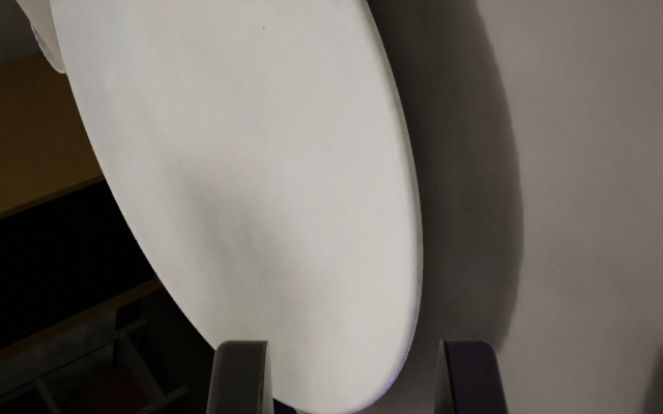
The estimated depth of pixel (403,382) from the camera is 6.5 inches.
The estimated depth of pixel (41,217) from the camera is 60.7 inches.
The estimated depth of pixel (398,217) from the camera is 4.8 inches.
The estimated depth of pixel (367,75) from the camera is 4.5 inches.
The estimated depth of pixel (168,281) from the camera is 8.7 inches.
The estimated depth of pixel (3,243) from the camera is 60.3 inches.
